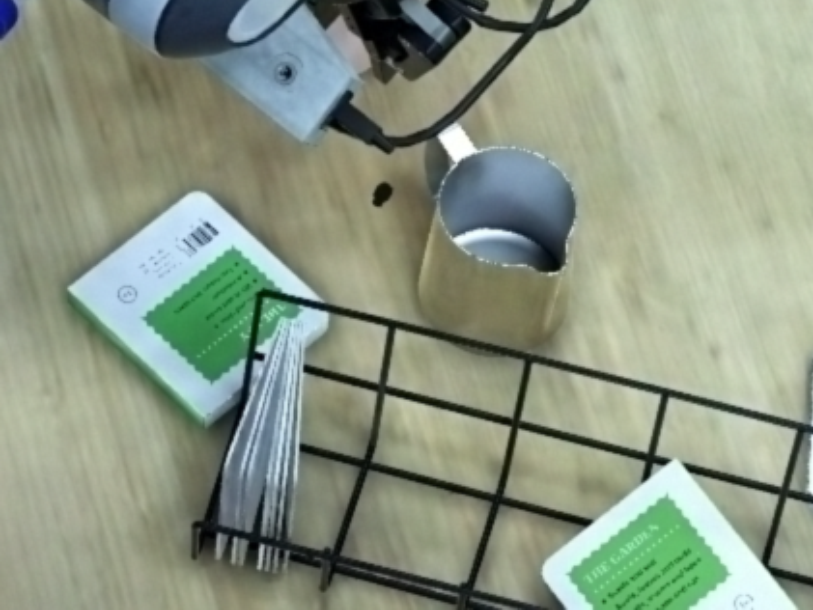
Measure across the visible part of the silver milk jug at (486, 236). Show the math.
Physical span ≈ 7.3 cm
Edge pixels: (429, 234), (573, 240)
Span in pixels = √((573 - 429)² + (240 - 234)²) = 144 px
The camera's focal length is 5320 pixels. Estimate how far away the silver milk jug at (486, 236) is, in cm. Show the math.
Depth = focal length · physical span / span in pixels = 5320 · 7.3 / 144 = 269.7 cm
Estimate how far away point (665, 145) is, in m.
2.74
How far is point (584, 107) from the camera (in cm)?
274.6
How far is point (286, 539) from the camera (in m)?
2.55
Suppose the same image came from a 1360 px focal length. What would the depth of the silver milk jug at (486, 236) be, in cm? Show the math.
Depth = focal length · physical span / span in pixels = 1360 · 7.3 / 144 = 68.9 cm
